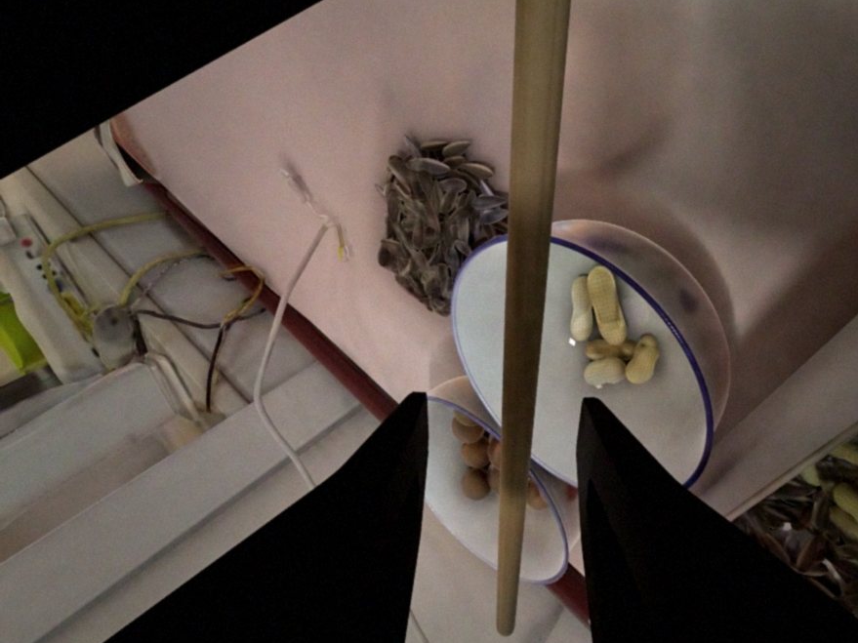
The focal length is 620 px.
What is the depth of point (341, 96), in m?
0.398
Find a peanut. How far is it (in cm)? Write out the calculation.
Position in the image: (610, 308)
Edge pixels: (596, 266), (616, 345)
Apparent span = √((616 - 596)² + (345 - 266)²) = 81 px
Real span ≈ 4.3 cm
Distance = focal length · real span / apparent span = 620 · 4.3 / 81 = 32.9 cm
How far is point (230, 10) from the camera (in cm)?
6.2
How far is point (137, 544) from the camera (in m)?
0.443
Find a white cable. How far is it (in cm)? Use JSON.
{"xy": [343, 249], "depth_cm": 46.3}
